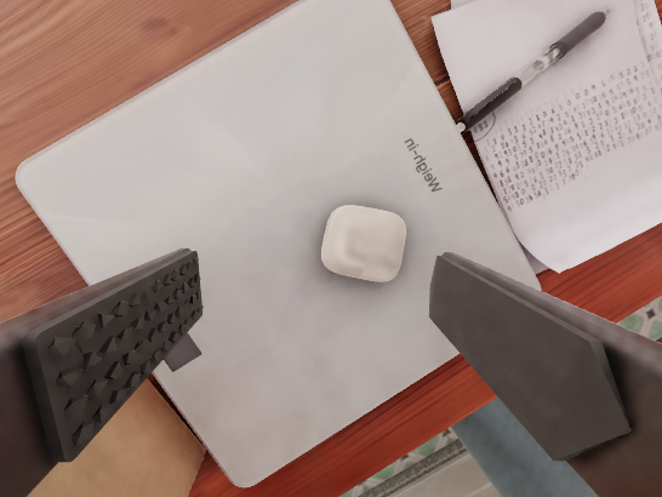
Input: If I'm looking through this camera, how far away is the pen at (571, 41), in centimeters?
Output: Approximately 17.2cm.
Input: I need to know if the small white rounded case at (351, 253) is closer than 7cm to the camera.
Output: No.
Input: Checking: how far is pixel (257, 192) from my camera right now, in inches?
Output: Approximately 6.0in.
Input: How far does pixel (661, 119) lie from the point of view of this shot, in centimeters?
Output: Approximately 19.8cm.
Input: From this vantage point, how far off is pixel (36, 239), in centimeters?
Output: Approximately 16.2cm.
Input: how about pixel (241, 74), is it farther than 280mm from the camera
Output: No.
